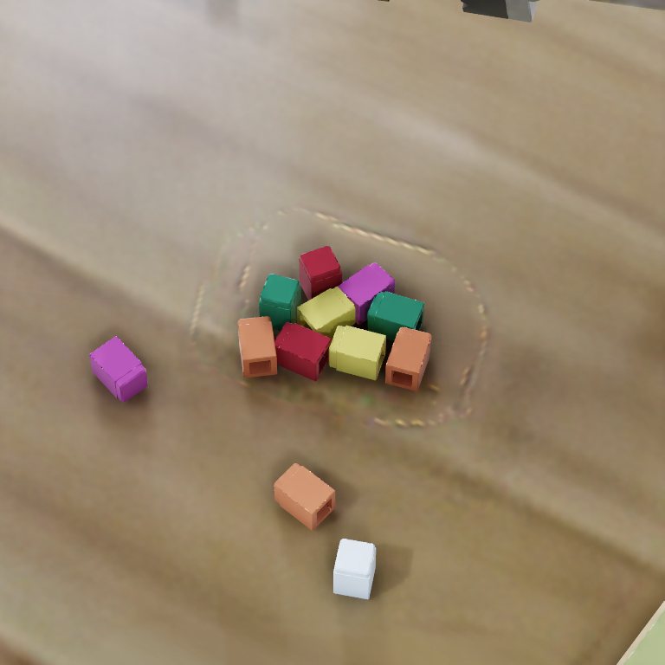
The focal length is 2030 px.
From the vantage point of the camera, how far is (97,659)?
424 millimetres

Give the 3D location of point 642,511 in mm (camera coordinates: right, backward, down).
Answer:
(68, -444, 39)

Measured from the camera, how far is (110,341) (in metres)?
0.458

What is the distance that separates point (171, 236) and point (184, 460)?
6.2 centimetres

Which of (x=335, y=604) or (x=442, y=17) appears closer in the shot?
(x=335, y=604)

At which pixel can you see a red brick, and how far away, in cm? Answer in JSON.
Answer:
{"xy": [289, 343], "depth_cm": 45.8}

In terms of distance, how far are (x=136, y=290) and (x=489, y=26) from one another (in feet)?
0.392

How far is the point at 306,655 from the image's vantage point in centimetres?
42.5

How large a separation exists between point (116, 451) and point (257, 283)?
55mm

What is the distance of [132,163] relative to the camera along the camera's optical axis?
49.7 centimetres

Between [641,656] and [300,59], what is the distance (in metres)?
0.182

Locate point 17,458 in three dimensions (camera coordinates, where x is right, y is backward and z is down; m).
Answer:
(-0.070, -0.451, 0.028)

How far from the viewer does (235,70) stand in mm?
514

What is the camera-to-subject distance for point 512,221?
1.599ft

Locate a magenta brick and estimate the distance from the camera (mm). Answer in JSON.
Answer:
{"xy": [116, 367], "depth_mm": 454}

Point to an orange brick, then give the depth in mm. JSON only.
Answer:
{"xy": [316, 505], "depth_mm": 435}

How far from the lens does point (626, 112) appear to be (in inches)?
19.94

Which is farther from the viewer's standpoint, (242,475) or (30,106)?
(30,106)

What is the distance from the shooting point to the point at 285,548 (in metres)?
0.438

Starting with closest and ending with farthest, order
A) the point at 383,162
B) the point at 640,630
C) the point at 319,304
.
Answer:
1. the point at 640,630
2. the point at 319,304
3. the point at 383,162
